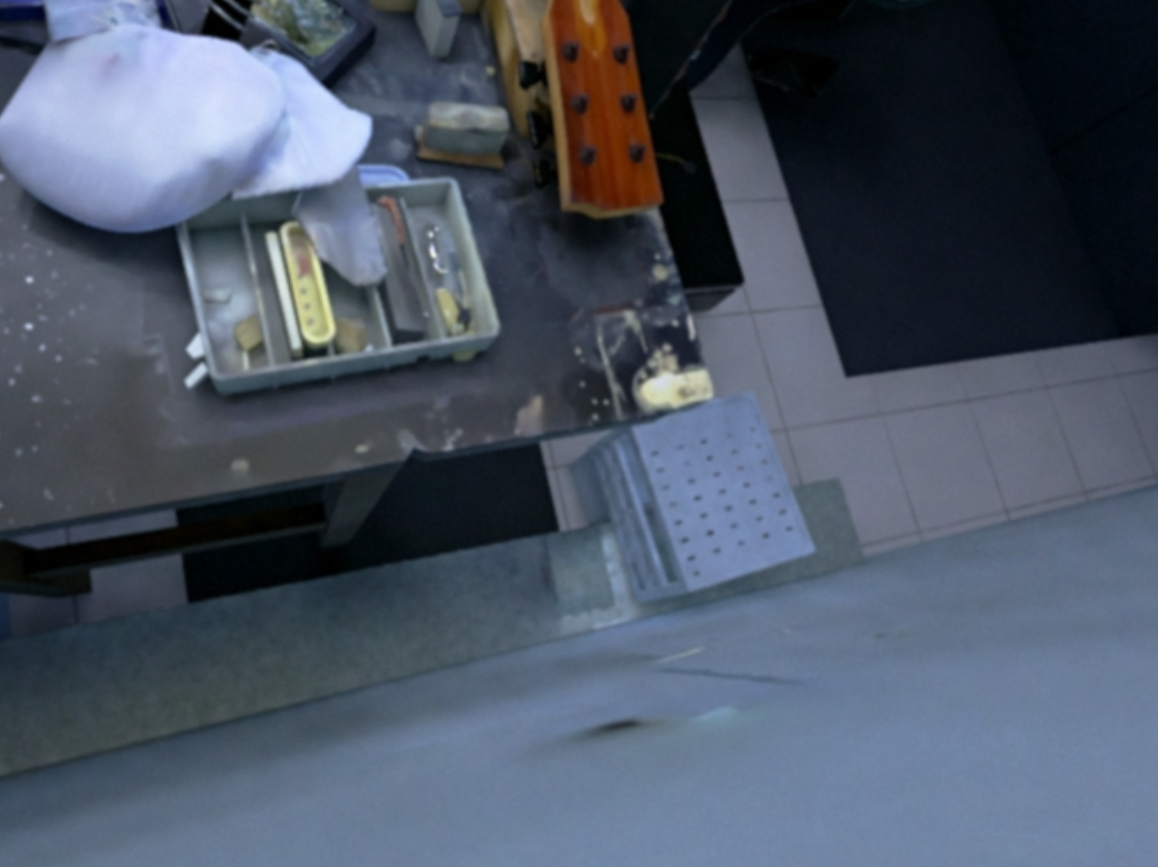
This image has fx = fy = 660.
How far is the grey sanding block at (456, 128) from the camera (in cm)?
47.7
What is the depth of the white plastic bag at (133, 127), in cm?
37.2
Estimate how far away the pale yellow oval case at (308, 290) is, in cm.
42.5
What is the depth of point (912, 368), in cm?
169.3
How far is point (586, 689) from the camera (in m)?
0.669
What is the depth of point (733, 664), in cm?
63.5
